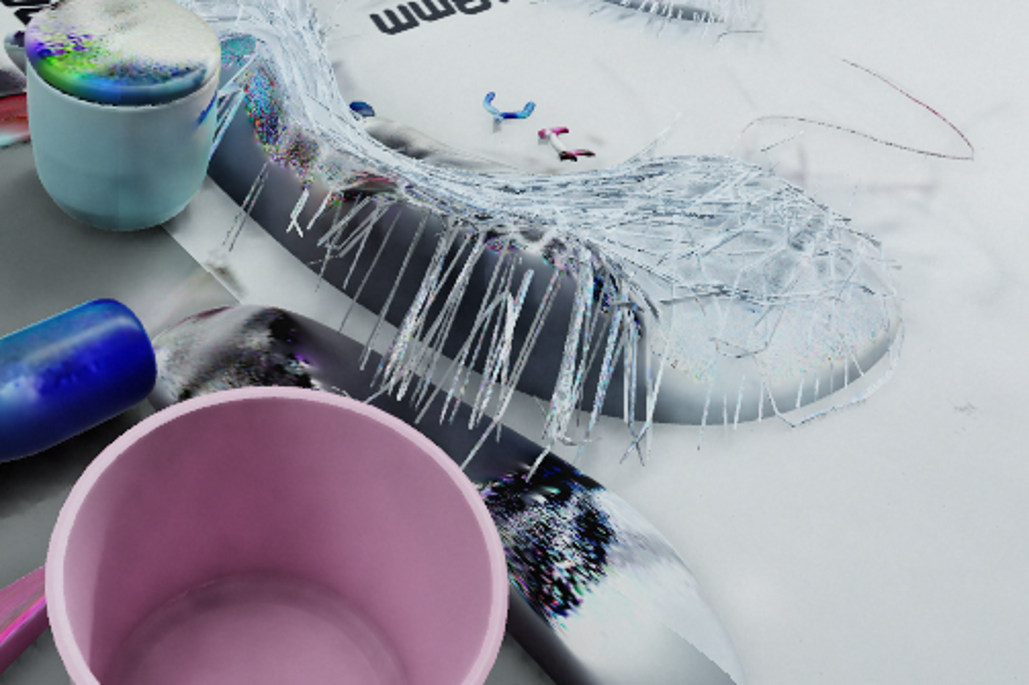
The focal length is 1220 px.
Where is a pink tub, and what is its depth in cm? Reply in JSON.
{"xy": [234, 567], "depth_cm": 36.0}
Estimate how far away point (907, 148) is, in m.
0.63
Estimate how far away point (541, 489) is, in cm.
40.2
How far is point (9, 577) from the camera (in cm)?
36.1
